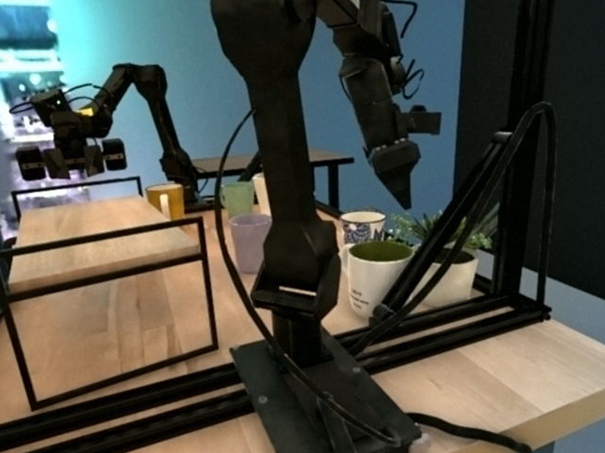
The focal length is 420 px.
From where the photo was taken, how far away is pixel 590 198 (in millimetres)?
2147

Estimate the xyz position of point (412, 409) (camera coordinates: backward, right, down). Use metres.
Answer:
(-0.440, 0.116, 0.193)

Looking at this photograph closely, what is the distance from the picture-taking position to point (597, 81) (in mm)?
2044

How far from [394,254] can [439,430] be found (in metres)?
0.297

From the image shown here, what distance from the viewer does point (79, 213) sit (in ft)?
2.346

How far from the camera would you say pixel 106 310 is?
0.693 metres

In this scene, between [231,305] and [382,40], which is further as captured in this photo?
[231,305]

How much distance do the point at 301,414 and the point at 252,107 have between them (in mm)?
295

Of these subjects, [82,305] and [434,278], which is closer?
[434,278]

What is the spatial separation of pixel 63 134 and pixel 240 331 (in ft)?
1.750

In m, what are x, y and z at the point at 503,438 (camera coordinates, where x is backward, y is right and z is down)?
(-0.392, 0.188, 0.199)

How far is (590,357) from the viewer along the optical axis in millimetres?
513

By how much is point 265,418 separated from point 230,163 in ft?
5.464

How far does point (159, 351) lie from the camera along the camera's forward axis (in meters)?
0.568

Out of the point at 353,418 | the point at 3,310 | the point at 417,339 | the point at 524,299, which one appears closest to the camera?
the point at 353,418

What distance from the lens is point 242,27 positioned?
0.360 m

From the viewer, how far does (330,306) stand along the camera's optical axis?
461 millimetres
